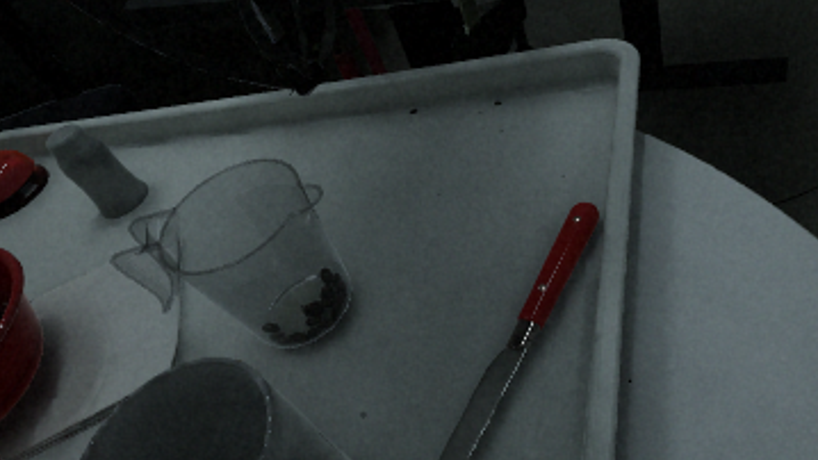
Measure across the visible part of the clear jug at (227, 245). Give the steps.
Actual size ≈ 10.2 cm
Opposite edges: (194, 187), (286, 348)
Size in the image = √((286 − 194)² + (348 − 187)²) = 185 px
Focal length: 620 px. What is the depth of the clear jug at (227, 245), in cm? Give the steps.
Depth = focal length × actual size ÷ size in the image = 620 × 10.2 ÷ 185 = 34.2 cm
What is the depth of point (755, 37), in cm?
159.4
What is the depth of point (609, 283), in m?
0.30
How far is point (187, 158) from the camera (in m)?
0.54
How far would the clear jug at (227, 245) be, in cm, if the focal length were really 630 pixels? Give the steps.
Depth = focal length × actual size ÷ size in the image = 630 × 10.2 ÷ 185 = 34.7 cm
